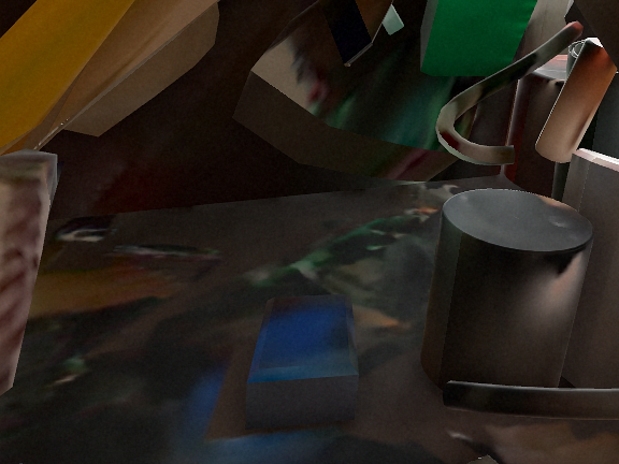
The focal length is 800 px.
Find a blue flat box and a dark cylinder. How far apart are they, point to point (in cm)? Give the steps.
Blue flat box: at (312, 336), depth ≈ 27.0 cm
Dark cylinder: at (494, 283), depth ≈ 25.2 cm
Difference in the image plane ≈ 6.0 cm
Depth difference = 27.0 - 25.2 = 1.8 cm
Straight-line distance = √(difference in the image plane² + depth difference²) = √(6.0² + 1.8²) = 6.3 cm
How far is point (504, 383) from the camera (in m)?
0.27
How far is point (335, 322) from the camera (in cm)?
28.0
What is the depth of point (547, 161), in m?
0.43
